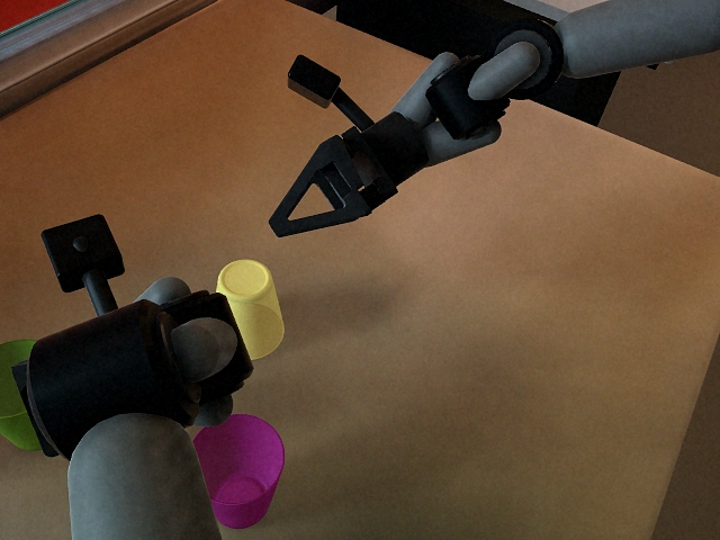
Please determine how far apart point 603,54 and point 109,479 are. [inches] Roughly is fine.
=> 18 inches.
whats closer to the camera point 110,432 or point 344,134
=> Point 110,432.
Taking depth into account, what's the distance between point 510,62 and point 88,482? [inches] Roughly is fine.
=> 17 inches.
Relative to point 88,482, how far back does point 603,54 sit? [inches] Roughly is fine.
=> 10 inches.
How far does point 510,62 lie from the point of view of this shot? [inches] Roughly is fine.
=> 21 inches.
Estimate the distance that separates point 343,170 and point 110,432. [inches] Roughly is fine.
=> 12 inches.
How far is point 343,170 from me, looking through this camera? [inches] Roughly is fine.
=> 21 inches.
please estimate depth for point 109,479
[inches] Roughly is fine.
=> 10 inches.
